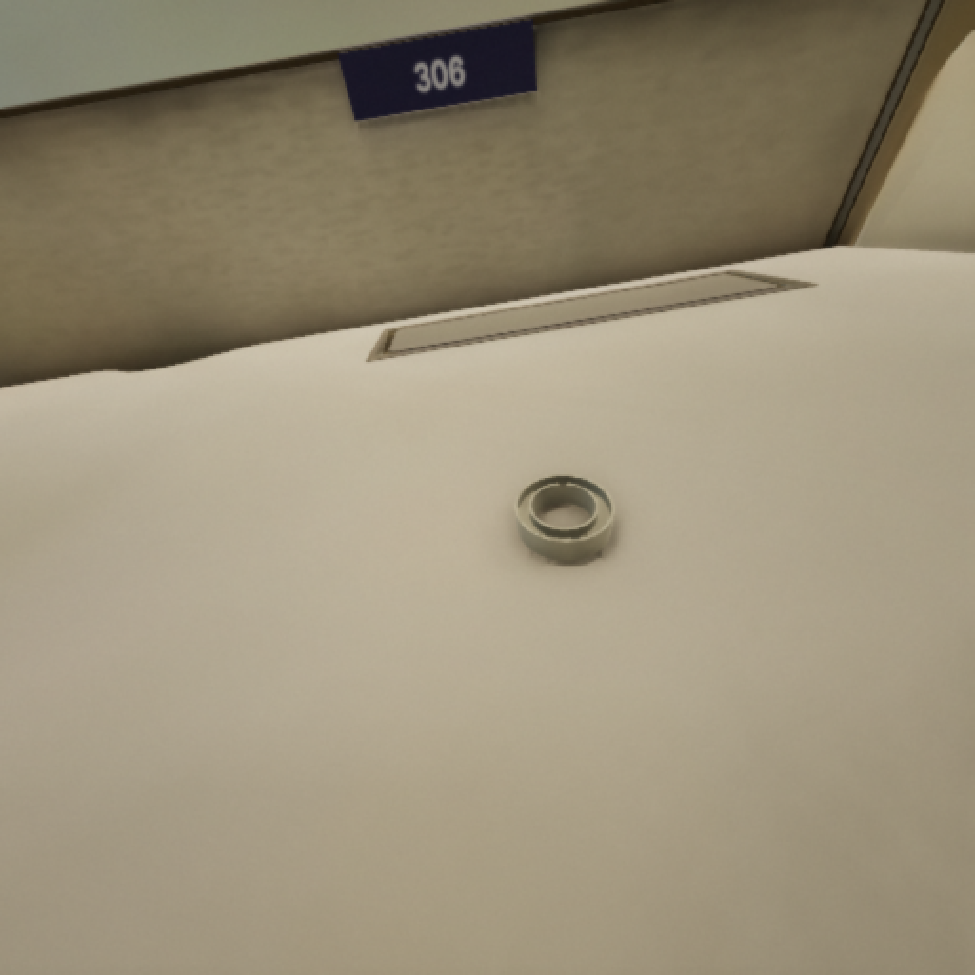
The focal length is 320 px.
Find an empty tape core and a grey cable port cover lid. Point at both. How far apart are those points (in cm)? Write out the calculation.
Empty tape core: pixel (600, 507), depth ≈ 13.4 cm
Grey cable port cover lid: pixel (486, 324), depth ≈ 40.7 cm
Gap in the image plane ≈ 21.7 cm
Depth gap = 40.7 - 13.4 = 27.3 cm
Distance = sqrt(gap in the image plane^2 + depth gap^2) = sqrt(21.7^2 + 27.3^2) = 34.9 cm
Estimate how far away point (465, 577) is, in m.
0.124
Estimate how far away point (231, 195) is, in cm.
41.8
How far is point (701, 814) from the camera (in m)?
0.070
